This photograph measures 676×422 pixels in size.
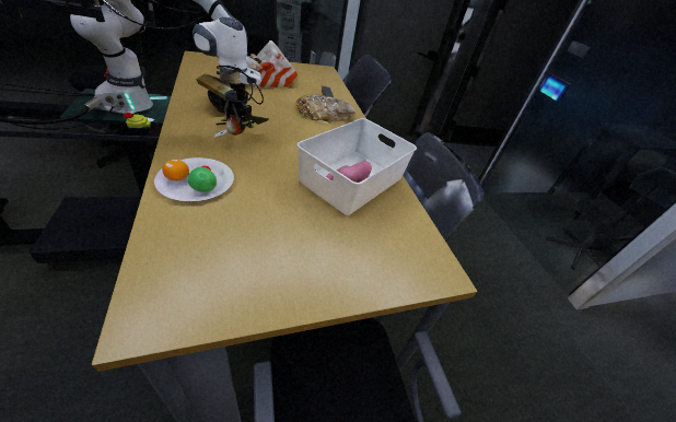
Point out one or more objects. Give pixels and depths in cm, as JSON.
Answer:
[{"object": "white plastic bin", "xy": [347, 191], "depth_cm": 94.9}]

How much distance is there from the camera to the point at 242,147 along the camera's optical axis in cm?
123.7

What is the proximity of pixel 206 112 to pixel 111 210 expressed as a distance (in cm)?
108.3

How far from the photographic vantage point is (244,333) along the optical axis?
2.305 feet

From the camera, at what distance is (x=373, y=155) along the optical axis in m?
1.28

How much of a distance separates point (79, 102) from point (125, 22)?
1.470 feet

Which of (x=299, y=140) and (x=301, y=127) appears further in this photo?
(x=301, y=127)

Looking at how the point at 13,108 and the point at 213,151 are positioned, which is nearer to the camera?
the point at 213,151

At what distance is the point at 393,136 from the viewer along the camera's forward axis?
117.6cm

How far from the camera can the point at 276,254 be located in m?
0.88

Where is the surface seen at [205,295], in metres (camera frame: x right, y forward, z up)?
(-0.312, 0.758, -0.200)

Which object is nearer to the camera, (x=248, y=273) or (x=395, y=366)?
(x=248, y=273)

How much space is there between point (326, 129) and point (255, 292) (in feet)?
2.96

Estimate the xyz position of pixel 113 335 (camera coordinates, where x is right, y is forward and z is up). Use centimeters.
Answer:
(-45.6, 67.0, -25.3)

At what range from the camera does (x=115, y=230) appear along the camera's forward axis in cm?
188.3

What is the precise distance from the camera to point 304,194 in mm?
1083

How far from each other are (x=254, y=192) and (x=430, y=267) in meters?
0.62

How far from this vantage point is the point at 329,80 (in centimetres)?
192.5
